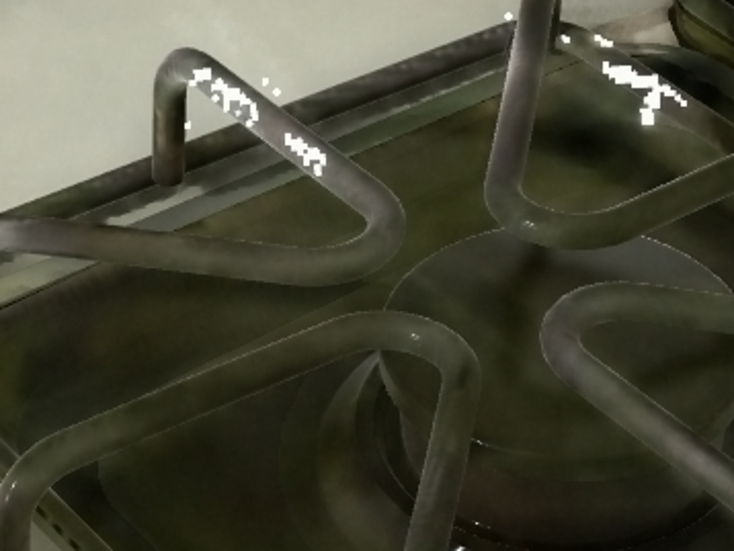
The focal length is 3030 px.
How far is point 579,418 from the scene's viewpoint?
57.4 centimetres

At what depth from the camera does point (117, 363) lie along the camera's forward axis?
633 mm

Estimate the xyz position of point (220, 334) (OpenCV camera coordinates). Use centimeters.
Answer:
(-3.1, 1.3, 64.4)

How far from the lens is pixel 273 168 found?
26.15 inches

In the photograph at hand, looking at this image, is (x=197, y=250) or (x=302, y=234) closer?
(x=197, y=250)

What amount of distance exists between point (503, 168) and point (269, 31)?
137 millimetres

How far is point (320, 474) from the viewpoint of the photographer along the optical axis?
61.0 centimetres

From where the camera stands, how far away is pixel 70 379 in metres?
0.627

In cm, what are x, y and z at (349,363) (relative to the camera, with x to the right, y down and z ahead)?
(-0.4, 1.9, 63.9)

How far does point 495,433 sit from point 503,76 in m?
0.144

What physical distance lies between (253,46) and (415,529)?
22.9 centimetres

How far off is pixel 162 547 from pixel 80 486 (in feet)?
0.077

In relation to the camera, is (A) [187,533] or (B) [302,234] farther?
(B) [302,234]

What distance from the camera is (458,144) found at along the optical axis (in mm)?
681

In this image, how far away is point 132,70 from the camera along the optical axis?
69.7 cm

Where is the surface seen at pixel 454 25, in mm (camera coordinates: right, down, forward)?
(21, -59, 712)

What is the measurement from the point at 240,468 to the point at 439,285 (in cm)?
5.5

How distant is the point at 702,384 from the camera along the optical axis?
582 millimetres

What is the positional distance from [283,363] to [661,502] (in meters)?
0.090

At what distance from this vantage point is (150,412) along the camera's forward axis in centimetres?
52.5
